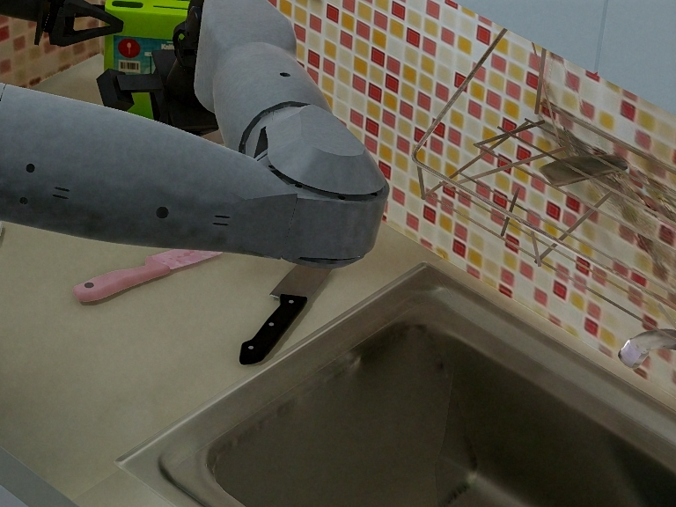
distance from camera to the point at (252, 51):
2.0 m
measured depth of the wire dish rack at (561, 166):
2.3 m
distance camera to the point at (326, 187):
1.8 m
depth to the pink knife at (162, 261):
2.5 m
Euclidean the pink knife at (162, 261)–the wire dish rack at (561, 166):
0.5 m
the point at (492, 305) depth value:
2.5 m
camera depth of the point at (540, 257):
2.1 m
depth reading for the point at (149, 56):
2.6 m
